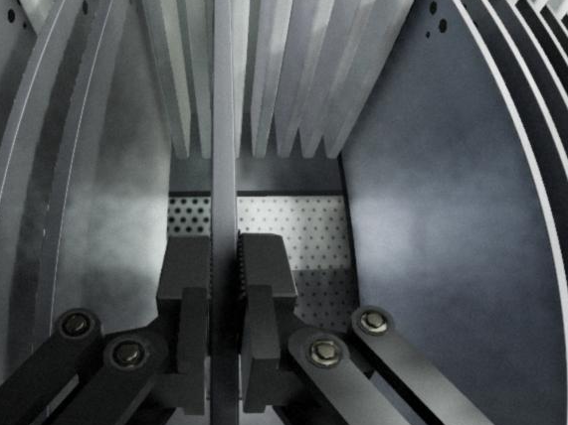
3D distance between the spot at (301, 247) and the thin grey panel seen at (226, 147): 244 mm
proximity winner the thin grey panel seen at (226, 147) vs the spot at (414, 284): the thin grey panel seen at (226, 147)
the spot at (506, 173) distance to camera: 136 mm
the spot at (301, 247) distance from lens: 323 mm
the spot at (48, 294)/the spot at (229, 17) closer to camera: the spot at (48, 294)
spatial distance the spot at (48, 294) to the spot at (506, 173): 165 mm
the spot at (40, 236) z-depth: 113 mm
